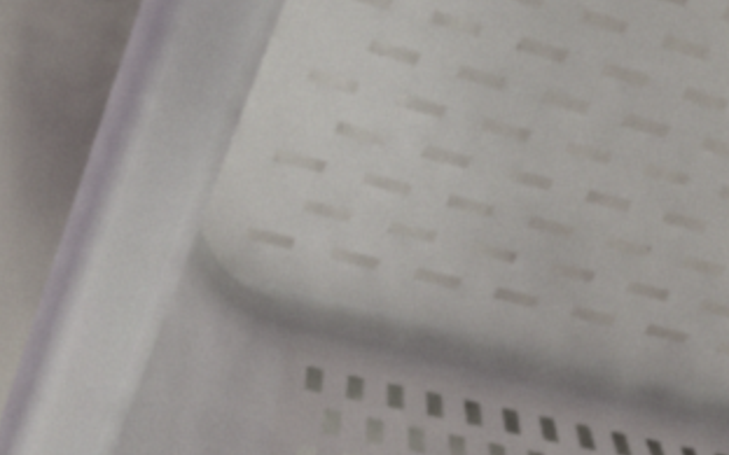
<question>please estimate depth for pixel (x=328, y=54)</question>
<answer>30.4 cm</answer>
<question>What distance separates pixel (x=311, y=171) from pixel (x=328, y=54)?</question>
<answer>2.5 cm</answer>
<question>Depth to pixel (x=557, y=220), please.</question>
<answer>33.4 cm</answer>
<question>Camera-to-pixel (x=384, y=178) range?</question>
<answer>32.1 cm</answer>
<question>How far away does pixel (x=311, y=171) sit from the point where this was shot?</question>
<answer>31.5 cm</answer>
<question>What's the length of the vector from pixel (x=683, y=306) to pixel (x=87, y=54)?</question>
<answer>14.6 cm</answer>
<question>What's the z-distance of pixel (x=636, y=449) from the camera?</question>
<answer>34.7 cm</answer>
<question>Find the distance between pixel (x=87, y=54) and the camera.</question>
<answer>29.3 cm</answer>
